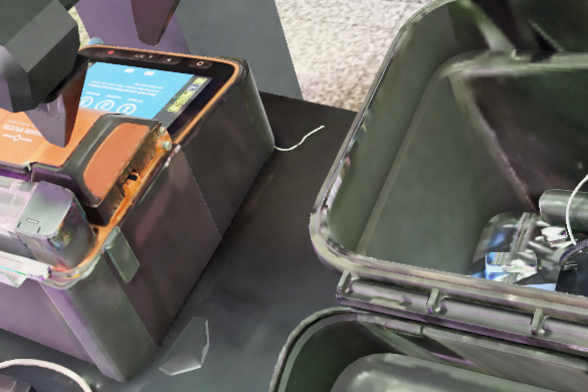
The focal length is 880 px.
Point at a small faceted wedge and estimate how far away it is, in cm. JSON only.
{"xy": [189, 349], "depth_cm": 49.9}
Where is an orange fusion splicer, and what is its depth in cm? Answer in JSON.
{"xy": [194, 155], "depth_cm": 50.8}
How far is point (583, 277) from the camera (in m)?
0.401
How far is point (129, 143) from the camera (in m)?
0.472
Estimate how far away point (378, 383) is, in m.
0.353
